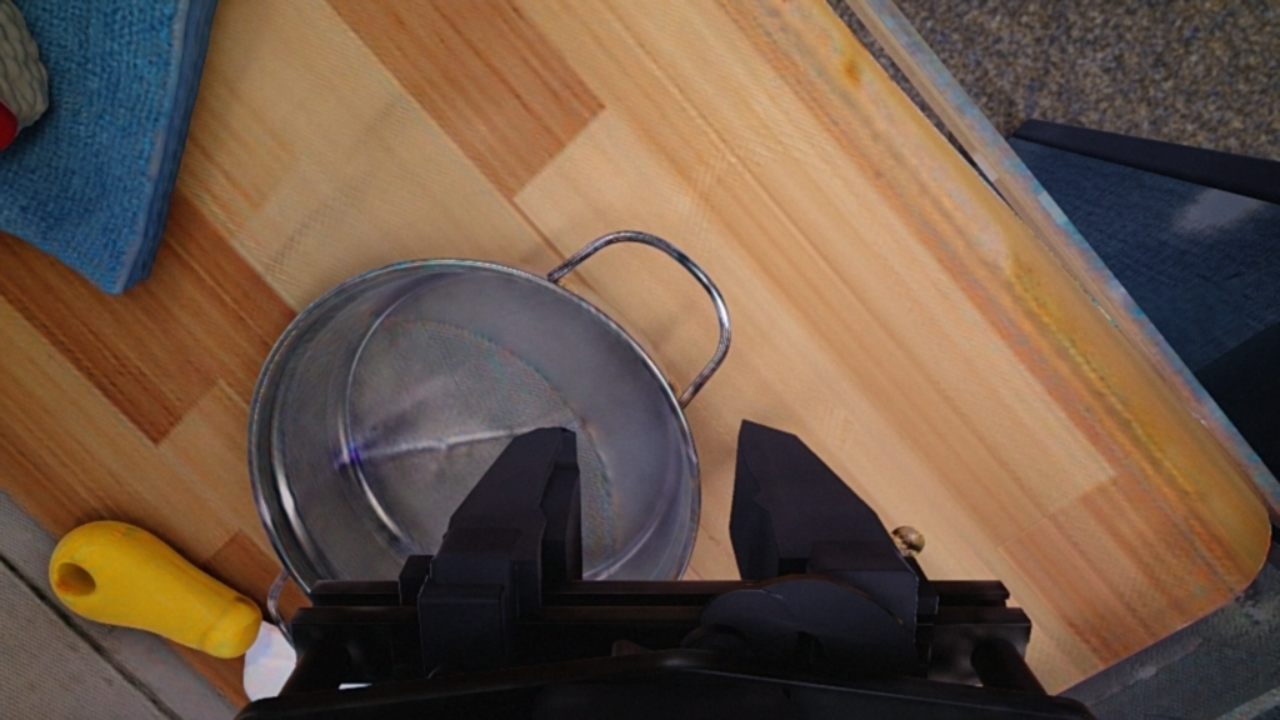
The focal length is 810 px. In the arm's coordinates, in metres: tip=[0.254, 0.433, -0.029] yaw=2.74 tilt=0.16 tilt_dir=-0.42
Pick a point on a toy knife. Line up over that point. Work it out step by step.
Toy knife: at (158, 600)
Going straight down, the gripper lands at: (676, 429)
Error right in the picture ≈ -0.134 m
Error up in the picture ≈ -0.052 m
Picture right, in the arm's axes = (cos(yaw), sin(yaw)) = (cos(2.74), sin(2.74)) = (-0.920, 0.391)
Picture up, in the arm's axes = (-sin(yaw), cos(yaw)) = (-0.391, -0.920)
Move = error right × picture right + error up × picture up = -0.134 × (-0.920, 0.391) + (-0.052) × (-0.391, -0.920) = (0.144, -0.005) m
New position = tip + move = (0.254, 0.433) + (0.144, -0.005) = (0.398, 0.428) m
Length of the move = √(0.144² + (-0.005)²) = 0.144 m
Lined up before moving (within 0.02 m)? 0.144 ≥ 0.02, so no
